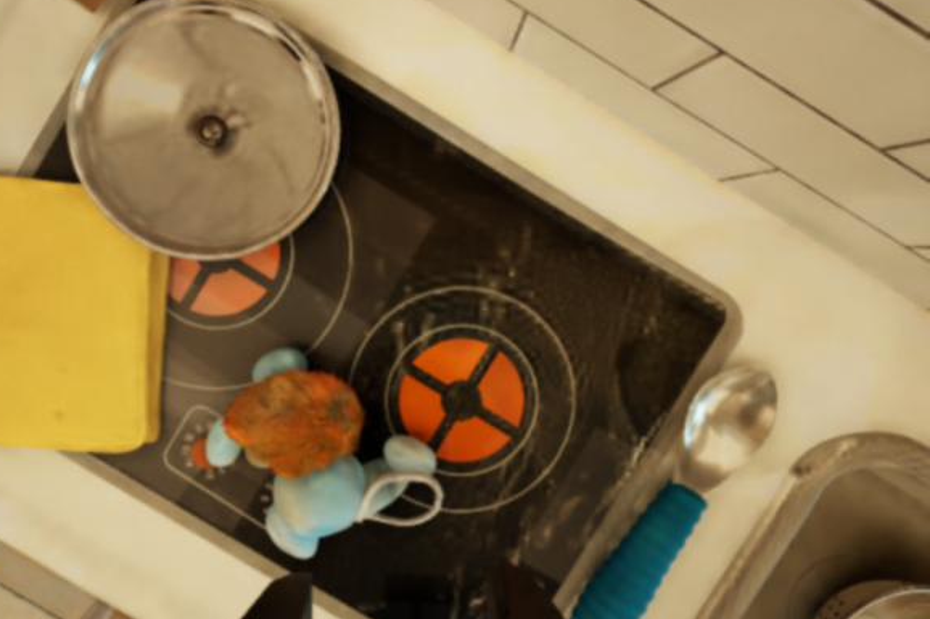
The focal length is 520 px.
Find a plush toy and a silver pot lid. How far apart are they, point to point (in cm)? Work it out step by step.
Plush toy: pixel (311, 441), depth ≈ 17.4 cm
Silver pot lid: pixel (179, 86), depth ≈ 19.1 cm
Gap across the image ≈ 13.6 cm
Depth gap = 19.1 - 17.4 = 1.7 cm
Straight-line distance = √(gap across the image² + depth gap²) = √(13.6² + 1.7²) = 13.7 cm
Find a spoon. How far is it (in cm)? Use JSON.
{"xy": [618, 597], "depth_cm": 19.9}
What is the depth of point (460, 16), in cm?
20.2
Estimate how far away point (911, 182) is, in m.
0.140
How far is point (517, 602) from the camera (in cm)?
13.6
